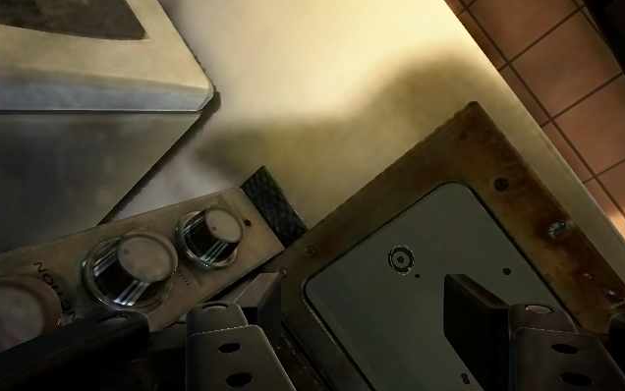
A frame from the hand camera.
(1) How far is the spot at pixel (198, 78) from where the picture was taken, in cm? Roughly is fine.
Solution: 30 centimetres.
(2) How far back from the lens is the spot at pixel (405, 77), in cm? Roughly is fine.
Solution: 26 centimetres.
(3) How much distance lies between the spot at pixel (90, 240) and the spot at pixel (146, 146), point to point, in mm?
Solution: 137 millimetres.
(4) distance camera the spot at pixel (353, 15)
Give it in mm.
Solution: 266 millimetres.
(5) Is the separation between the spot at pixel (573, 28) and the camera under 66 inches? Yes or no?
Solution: Yes.
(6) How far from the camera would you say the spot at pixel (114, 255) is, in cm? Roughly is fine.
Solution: 18 centimetres.
